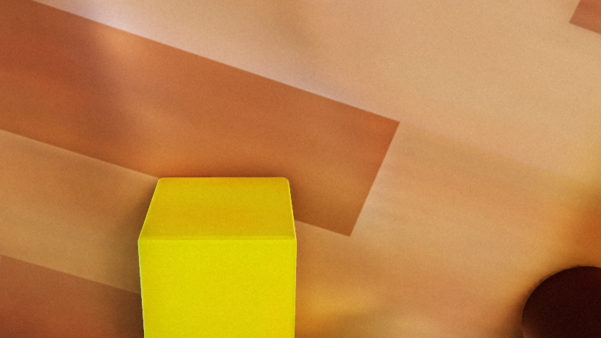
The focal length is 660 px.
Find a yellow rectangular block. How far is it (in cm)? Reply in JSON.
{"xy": [214, 300], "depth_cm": 12.2}
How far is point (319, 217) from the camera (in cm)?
14.9
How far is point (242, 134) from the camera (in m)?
0.142
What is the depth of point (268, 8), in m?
0.133
